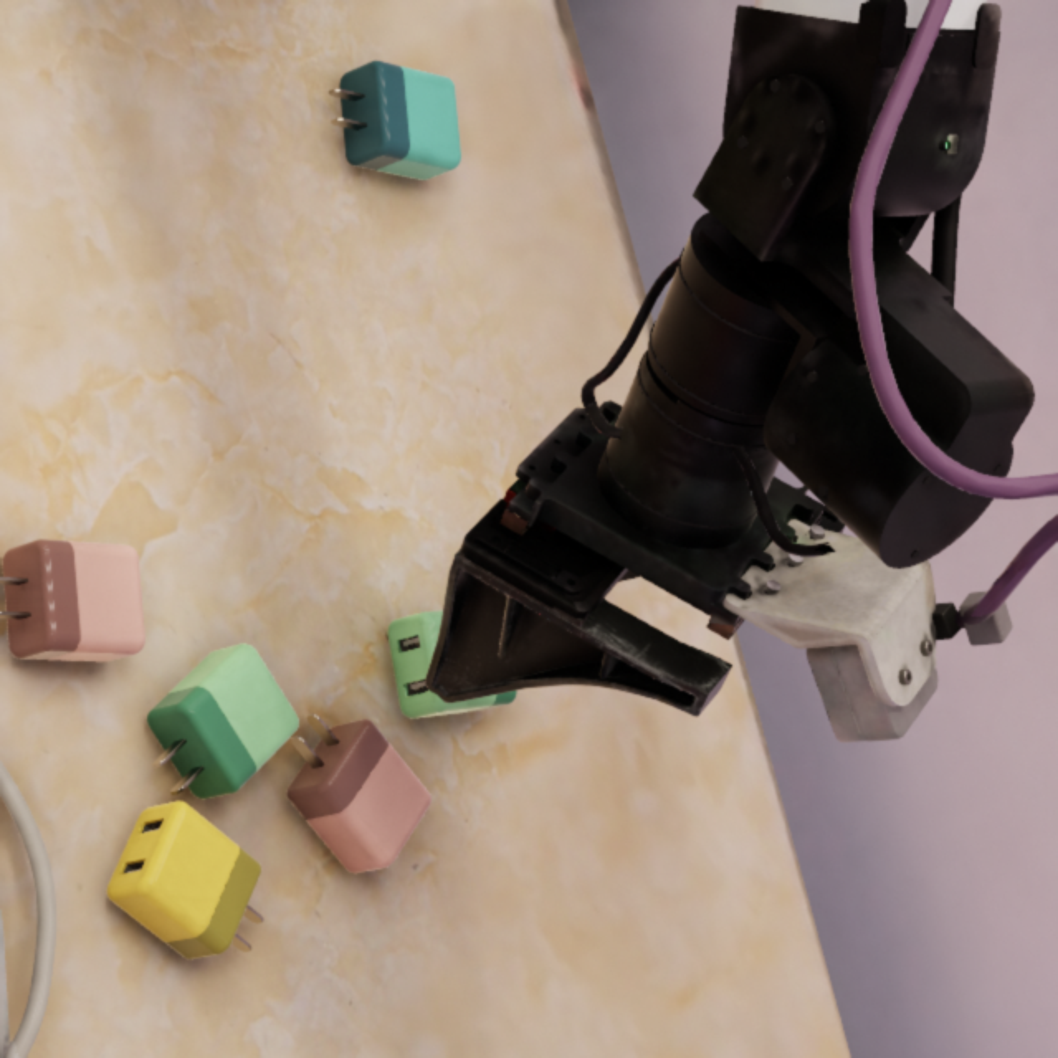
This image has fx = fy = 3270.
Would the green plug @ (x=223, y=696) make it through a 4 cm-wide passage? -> No
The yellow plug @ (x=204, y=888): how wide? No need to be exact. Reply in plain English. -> Around 5 cm, I'd say.
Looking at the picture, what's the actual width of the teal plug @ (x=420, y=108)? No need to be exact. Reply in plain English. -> I'd put it at 5 cm.
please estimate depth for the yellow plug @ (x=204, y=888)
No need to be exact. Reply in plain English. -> Roughly 121 cm from the viewpoint.
